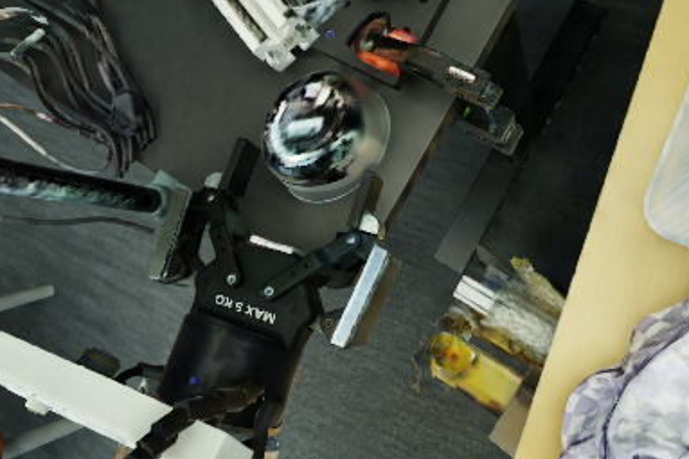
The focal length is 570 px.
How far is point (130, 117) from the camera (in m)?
0.435
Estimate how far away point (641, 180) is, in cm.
44.5
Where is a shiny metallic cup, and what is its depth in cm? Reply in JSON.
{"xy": [351, 130], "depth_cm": 35.2}
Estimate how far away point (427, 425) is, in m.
1.180
